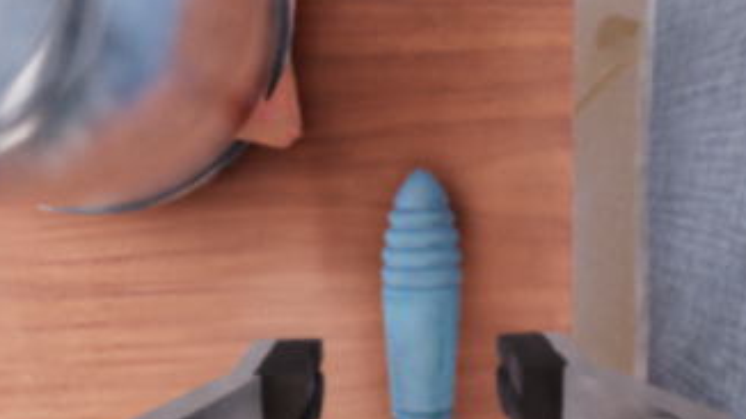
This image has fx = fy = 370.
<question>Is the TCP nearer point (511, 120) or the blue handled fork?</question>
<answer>The blue handled fork is closer.</answer>
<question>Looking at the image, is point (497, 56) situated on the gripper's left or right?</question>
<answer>Should be right.</answer>
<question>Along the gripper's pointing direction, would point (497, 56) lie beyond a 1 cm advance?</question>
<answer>yep</answer>
